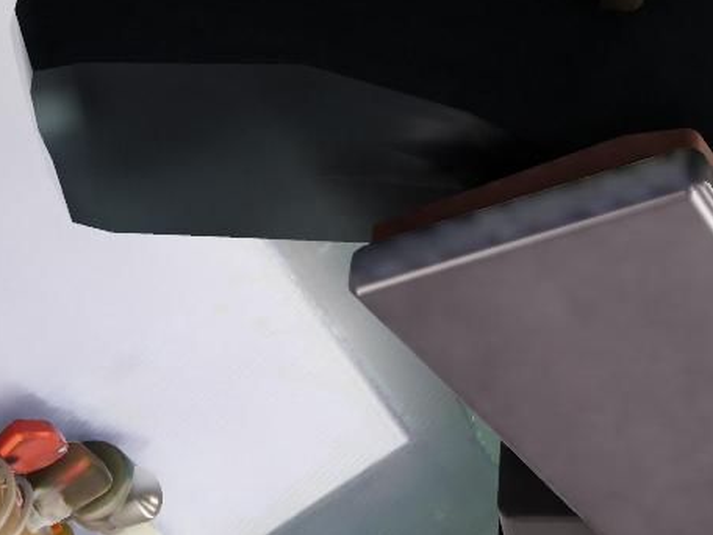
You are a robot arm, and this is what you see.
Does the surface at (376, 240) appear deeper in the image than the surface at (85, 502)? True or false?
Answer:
false
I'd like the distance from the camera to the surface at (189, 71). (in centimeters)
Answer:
~10.6cm
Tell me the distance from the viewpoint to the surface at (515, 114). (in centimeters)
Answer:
~10.2cm
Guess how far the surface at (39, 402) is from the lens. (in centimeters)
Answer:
~46.8cm
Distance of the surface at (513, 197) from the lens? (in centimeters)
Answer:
~9.8cm
